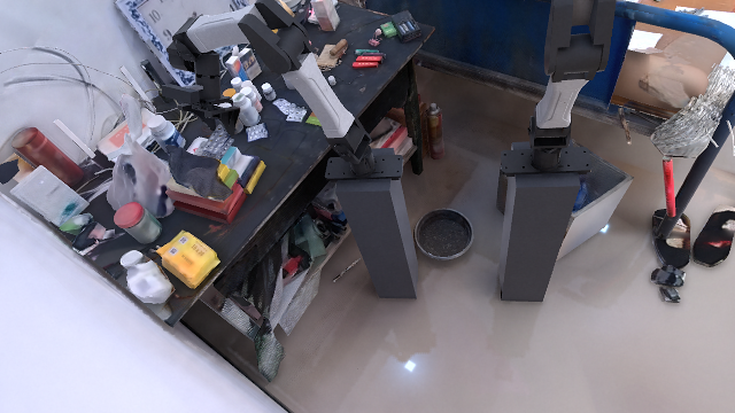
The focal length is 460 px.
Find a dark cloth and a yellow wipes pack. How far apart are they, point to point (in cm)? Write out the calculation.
Dark cloth: at (204, 174), depth ≈ 107.5 cm
Yellow wipes pack: at (196, 263), depth ≈ 108.4 cm
Difference in the image plane ≈ 20.8 cm
Depth difference = 108.4 − 107.5 = 0.9 cm
Total distance = √(difference in the image plane² + depth difference²) = √(20.8² + 0.9²) = 20.8 cm
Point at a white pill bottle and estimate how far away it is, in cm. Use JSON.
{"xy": [249, 113], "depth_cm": 132.4}
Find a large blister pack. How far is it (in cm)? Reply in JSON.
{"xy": [216, 141], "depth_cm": 118.9}
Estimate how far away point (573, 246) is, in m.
1.677
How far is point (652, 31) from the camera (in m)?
1.438
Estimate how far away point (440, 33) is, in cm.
157.1
